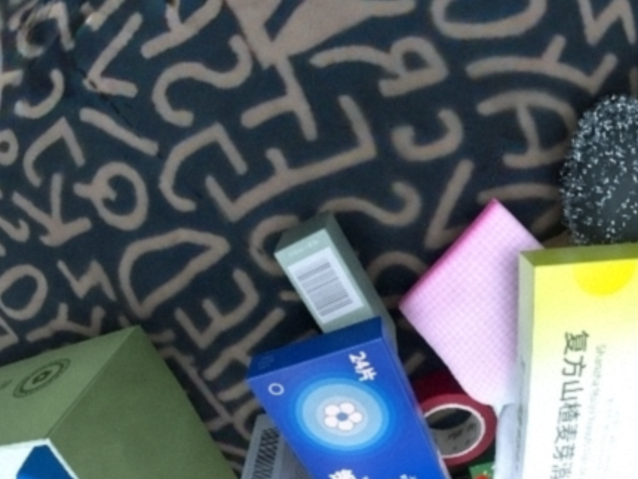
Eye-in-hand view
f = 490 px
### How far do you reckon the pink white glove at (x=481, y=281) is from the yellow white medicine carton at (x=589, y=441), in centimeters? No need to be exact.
7 centimeters.

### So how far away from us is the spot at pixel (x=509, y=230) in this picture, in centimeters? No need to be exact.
17 centimeters.

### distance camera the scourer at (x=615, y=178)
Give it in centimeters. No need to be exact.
15 centimeters.

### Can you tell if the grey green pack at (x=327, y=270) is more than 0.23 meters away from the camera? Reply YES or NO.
NO.

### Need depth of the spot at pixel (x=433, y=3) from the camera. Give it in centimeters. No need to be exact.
16 centimeters.

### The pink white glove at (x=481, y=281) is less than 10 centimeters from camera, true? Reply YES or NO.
NO.

